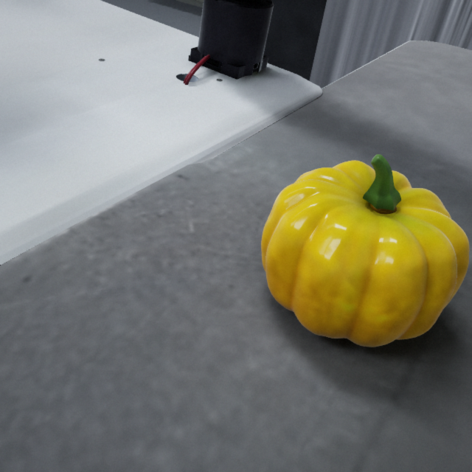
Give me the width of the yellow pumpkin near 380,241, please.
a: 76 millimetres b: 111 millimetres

a

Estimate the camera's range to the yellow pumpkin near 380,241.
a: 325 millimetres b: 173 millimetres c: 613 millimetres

b

